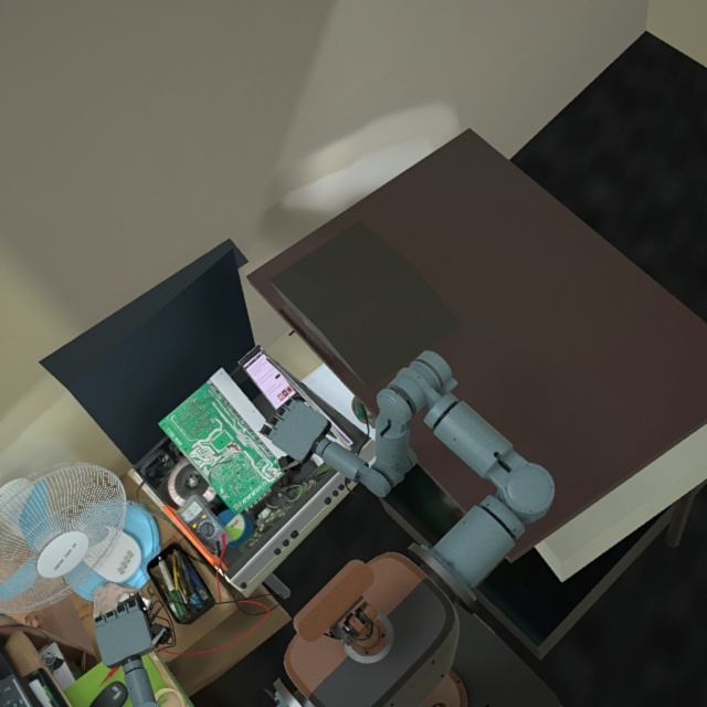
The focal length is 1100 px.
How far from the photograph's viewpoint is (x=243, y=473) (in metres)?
2.61

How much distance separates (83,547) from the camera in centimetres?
257.6

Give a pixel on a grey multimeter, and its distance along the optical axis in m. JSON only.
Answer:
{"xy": [199, 525], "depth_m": 2.570}

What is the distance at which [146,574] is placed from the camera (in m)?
2.86

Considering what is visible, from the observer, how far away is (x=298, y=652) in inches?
74.92

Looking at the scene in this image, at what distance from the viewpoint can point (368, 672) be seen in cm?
186.8

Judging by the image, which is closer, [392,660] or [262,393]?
[392,660]

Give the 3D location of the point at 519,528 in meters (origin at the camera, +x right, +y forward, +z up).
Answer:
(0.304, 2.005, -0.320)

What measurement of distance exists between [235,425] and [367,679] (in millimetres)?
908

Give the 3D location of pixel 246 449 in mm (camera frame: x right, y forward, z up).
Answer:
(-255, 2621, -228)

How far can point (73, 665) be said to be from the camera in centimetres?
286.5

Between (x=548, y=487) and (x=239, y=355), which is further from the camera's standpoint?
(x=239, y=355)

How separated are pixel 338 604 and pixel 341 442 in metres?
0.87

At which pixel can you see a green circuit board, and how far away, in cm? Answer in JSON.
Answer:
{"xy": [206, 423], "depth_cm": 262.6}

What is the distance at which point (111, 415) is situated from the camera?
2.71 meters

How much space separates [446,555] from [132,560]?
1.16m

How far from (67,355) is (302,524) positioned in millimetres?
686

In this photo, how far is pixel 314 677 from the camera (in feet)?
6.17
